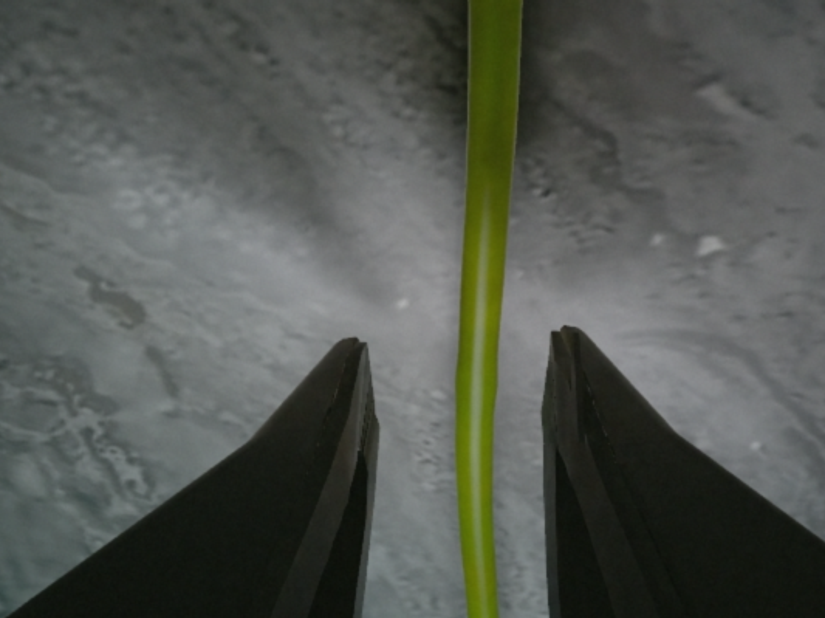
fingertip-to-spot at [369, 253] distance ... 22 mm.
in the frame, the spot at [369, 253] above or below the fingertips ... Above.
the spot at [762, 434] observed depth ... 138 mm.
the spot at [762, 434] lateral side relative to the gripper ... Right.
